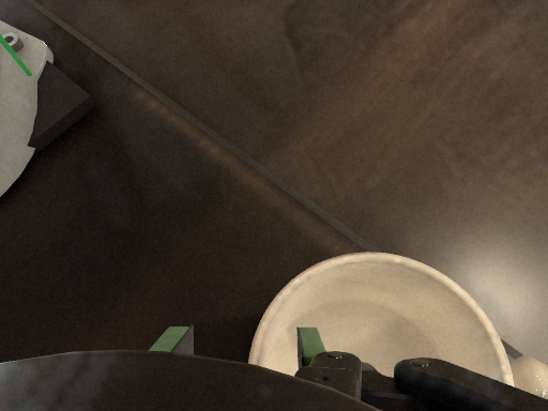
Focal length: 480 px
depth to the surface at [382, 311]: 9.2 in
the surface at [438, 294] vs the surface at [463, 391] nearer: The surface at [463, 391]
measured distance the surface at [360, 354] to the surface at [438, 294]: 3.0 in
